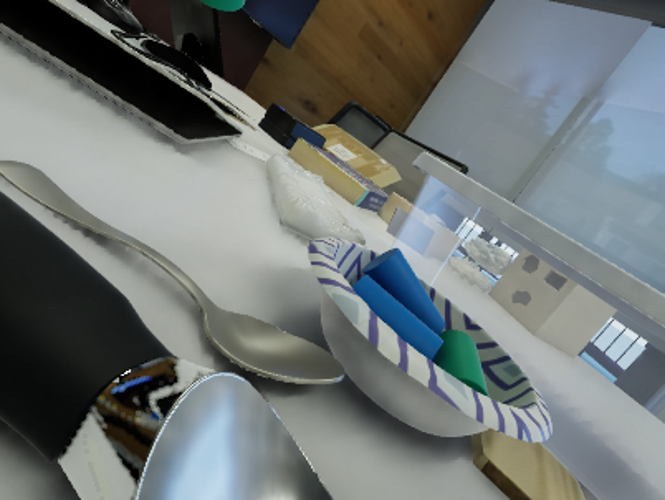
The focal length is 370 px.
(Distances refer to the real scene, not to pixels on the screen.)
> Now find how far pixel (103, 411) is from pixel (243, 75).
2.044 metres
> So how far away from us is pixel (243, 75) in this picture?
1.865 metres
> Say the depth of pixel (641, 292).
0.204 metres
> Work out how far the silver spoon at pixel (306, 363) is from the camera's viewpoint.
0.153 metres
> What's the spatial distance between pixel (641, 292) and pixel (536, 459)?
0.112 metres
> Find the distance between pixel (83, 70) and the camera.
0.339 metres
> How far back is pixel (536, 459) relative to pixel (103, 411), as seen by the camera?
0.130 metres
